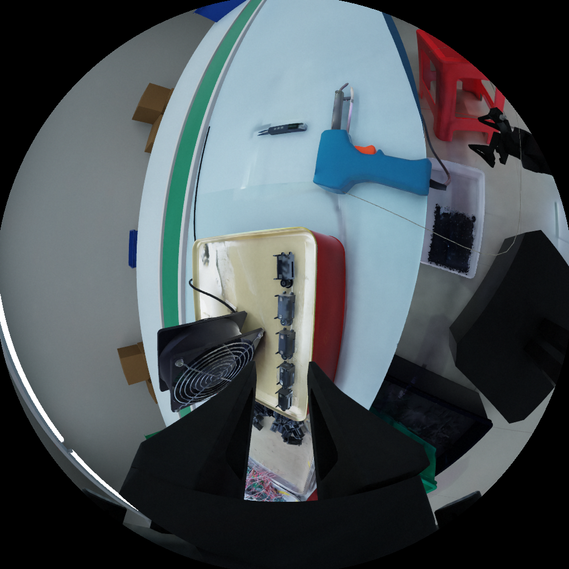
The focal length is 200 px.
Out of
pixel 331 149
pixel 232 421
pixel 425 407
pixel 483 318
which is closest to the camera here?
pixel 232 421

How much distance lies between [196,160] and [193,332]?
45.5cm

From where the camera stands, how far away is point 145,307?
32.36 inches

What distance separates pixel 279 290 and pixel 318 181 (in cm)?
13.6

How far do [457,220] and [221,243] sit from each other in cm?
93.2

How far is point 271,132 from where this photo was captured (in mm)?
266

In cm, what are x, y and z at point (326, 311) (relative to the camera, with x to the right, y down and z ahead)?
(4.4, 2.8, 20.6)

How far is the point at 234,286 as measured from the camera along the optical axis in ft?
0.867

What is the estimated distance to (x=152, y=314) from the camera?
74.3 cm

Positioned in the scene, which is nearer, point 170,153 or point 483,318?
point 483,318

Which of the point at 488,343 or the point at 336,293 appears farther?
the point at 488,343

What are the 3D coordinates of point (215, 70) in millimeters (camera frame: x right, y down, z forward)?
(-250, -774, 386)

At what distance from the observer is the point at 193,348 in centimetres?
17.5

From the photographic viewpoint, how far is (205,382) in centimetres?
20.0

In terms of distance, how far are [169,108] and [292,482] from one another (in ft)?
5.361

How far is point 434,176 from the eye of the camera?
25.49 inches

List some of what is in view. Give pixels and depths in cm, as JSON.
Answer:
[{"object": "blue soldering gun", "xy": [355, 167], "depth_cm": 18.4}, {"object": "black fan", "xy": [181, 359], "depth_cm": 15.1}, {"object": "dark grey plastic housing", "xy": [287, 352], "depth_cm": 20.5}, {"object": "dark grey tweezers", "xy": [302, 125], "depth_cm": 23.1}, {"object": "red tin box", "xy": [329, 309], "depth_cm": 21.0}]

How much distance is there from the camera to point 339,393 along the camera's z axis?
2.59 inches
